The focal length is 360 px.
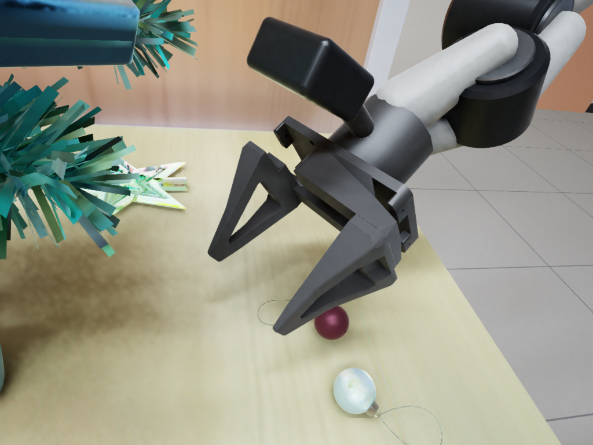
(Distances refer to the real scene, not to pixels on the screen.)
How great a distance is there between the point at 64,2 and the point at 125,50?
0.019 metres

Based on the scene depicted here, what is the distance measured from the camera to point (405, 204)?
0.604 ft

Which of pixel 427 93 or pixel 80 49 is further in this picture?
pixel 427 93

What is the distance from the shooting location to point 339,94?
0.150 m

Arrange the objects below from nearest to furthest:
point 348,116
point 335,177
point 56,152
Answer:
point 56,152 < point 348,116 < point 335,177

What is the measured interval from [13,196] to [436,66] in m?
0.207

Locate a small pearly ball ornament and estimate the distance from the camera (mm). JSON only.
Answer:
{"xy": [352, 392], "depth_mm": 223}

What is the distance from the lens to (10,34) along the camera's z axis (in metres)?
0.075

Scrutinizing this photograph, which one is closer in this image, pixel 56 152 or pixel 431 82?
pixel 56 152

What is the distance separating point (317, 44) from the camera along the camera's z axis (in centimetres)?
13.4

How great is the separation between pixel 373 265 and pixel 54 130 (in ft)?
0.553

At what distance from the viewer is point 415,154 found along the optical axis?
0.215m

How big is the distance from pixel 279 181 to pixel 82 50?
0.541ft

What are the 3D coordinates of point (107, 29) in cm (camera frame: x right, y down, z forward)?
(-4.7, -4.8, 8.9)

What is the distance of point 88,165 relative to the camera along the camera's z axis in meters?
0.075

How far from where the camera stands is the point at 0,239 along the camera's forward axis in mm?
73

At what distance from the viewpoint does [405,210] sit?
188 millimetres

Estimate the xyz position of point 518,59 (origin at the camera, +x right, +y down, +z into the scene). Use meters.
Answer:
(0.121, -0.089, 0.195)
